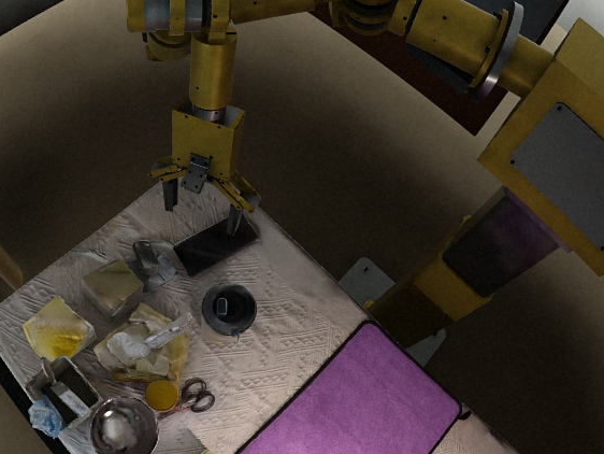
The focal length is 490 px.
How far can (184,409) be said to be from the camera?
832mm

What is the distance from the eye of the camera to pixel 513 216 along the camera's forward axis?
0.836 meters

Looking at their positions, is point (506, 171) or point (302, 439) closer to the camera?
point (506, 171)

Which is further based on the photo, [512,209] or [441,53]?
[512,209]

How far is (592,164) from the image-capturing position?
0.638m

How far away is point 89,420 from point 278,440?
1.134ft

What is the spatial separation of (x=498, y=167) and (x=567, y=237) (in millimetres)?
172

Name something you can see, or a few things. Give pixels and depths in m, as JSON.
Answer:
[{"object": "box", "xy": [113, 288], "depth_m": 0.826}]

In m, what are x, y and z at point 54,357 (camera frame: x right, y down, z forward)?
(-0.424, 0.238, 0.760)

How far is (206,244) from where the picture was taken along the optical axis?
38.26 inches

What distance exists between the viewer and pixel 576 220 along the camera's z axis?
719 millimetres

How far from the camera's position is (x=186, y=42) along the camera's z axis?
54.2cm

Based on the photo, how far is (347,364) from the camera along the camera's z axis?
94.1 centimetres

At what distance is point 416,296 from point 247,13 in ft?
2.647

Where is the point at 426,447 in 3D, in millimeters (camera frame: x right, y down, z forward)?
(261, 435, 899)

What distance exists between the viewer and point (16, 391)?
52.16 inches

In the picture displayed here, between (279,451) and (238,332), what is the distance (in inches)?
10.39

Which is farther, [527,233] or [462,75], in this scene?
[527,233]
